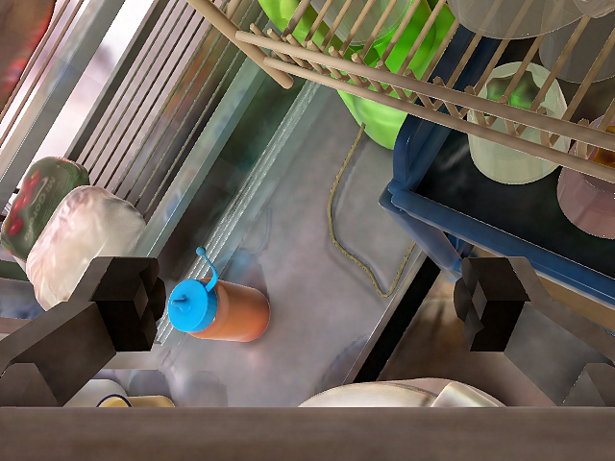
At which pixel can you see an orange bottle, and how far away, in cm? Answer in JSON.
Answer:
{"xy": [238, 305], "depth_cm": 53.2}

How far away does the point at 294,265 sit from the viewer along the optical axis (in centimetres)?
59.7

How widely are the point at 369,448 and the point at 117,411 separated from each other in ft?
0.125

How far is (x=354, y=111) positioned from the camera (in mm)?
531

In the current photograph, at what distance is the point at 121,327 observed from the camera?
0.339 feet

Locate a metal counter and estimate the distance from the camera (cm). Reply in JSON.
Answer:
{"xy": [303, 125], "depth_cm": 62.8}

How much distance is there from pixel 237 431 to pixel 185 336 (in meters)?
0.623

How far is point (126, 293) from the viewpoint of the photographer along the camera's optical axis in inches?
3.93

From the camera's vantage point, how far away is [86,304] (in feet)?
0.317

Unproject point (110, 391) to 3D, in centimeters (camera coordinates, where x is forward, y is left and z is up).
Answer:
(65.6, 29.0, -23.6)

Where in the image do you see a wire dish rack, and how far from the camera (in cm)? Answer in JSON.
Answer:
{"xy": [523, 116], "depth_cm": 16.3}

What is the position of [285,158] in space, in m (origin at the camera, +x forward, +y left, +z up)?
(0.633, 0.031, 0.101)

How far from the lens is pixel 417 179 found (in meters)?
0.332

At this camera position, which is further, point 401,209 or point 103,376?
point 103,376

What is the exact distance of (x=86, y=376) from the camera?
0.335 feet

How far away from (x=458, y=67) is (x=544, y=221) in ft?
0.444

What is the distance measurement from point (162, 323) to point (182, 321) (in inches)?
6.02

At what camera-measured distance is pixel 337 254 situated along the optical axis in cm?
57.2

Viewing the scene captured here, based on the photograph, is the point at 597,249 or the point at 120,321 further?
the point at 597,249

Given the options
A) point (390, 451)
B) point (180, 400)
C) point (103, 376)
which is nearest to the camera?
point (390, 451)
